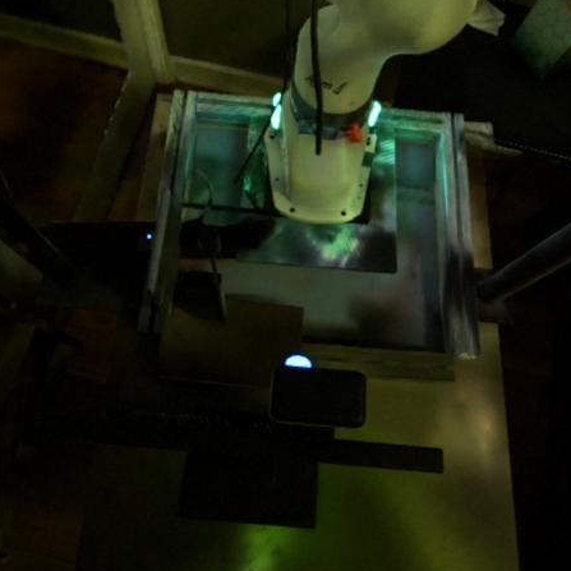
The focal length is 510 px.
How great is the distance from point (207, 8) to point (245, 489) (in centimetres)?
131.1

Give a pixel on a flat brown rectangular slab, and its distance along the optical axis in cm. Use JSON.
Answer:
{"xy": [240, 346], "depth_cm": 73.3}

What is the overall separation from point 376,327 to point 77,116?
0.917 m

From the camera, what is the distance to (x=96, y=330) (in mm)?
1485

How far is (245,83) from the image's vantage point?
171.2 centimetres

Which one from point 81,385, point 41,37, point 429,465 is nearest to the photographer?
point 429,465

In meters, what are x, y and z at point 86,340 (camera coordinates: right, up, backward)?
(-0.573, -0.156, -1.475)

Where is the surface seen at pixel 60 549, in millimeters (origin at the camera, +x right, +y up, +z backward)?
(-569, -666, -1325)

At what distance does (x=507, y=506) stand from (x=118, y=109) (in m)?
1.364

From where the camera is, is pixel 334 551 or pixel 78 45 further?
pixel 78 45

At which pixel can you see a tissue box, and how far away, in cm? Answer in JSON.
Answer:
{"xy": [565, 32], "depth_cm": 93.4}

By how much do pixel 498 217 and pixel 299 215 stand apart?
114.2cm

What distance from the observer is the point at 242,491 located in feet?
2.344

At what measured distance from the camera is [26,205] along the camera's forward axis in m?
1.106

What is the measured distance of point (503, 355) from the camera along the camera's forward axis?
155.4cm

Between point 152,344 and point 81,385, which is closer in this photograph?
point 152,344

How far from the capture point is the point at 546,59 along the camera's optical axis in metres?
0.999

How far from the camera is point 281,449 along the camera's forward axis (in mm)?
425

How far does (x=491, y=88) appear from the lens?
1.023 m
